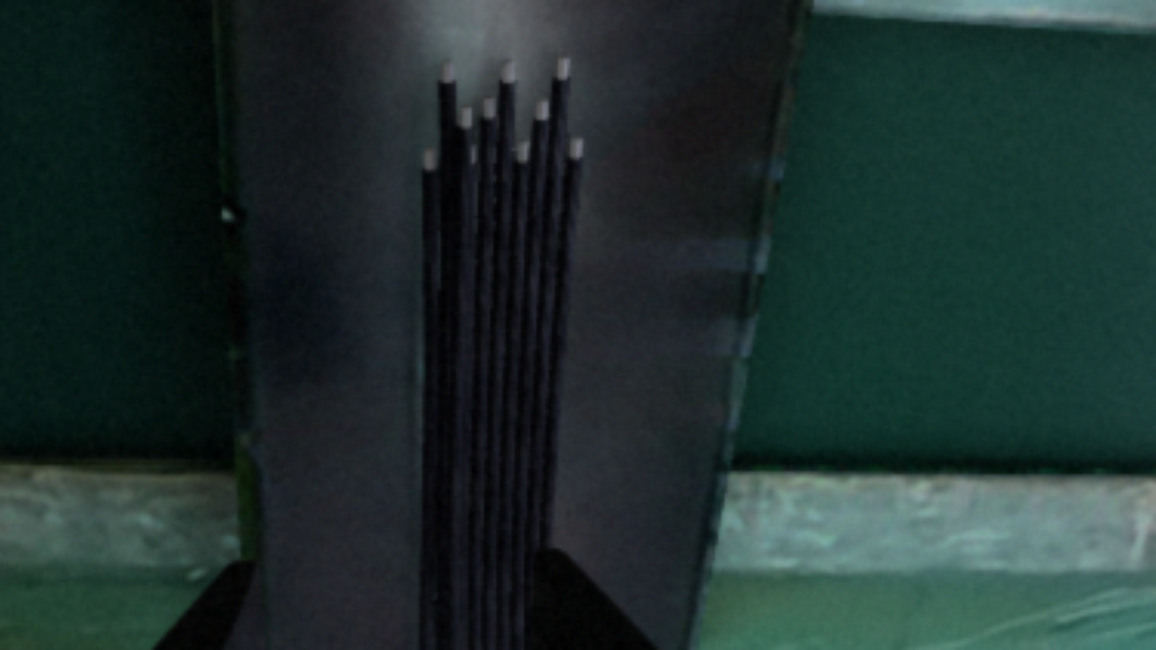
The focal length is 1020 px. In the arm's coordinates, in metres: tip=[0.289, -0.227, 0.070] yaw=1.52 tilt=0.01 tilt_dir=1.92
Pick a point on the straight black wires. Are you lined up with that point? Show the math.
Straight black wires: pixel (516, 325)
Going straight down, the gripper lands at: (394, 434)
Gap right in the picture ≈ 0.016 m
Gap up in the picture ≈ 0.018 m
Picture right, in the arm's axes = (cos(yaw), sin(yaw)) = (cos(1.52), sin(1.52)) = (0.051, 0.999)
Picture up, in the arm's axes = (-sin(yaw), cos(yaw)) = (-0.999, 0.051)
Move = gap right * picture right + gap up * picture up = 0.016 * (0.051, 0.999) + 0.018 * (-0.999, 0.051) = (-0.017, 0.017) m
Target = tip + move = (0.289, -0.227) + (-0.017, 0.017) = (0.272, -0.210) m
Length of the move = sqrt((-0.017)^2 + 0.017^2) = 0.024 m
Lined up (within 0.02 m)? 0.024 >= 0.02, so no
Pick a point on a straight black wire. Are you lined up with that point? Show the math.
Straight black wire: pixel (531, 549)
Going straight down, the gripper lands at: (394, 434)
Gap right in the picture ≈ 0.020 m
Gap up in the picture ≈ -0.020 m
Picture right, in the arm's axes = (cos(yaw), sin(yaw)) = (cos(1.52), sin(1.52)) = (0.051, 0.999)
Picture up, in the arm's axes = (-sin(yaw), cos(yaw)) = (-0.999, 0.051)
Move = gap right * picture right + gap up * picture up = 0.020 * (0.051, 0.999) + (-0.020) * (-0.999, 0.051) = (0.021, 0.019) m
Target = tip + move = (0.289, -0.227) + (0.021, 0.019) = (0.310, -0.208) m
Length of the move = sqrt(0.021^2 + 0.019^2) = 0.028 m
Lined up (within 0.02 m)? 0.028 >= 0.02, so no
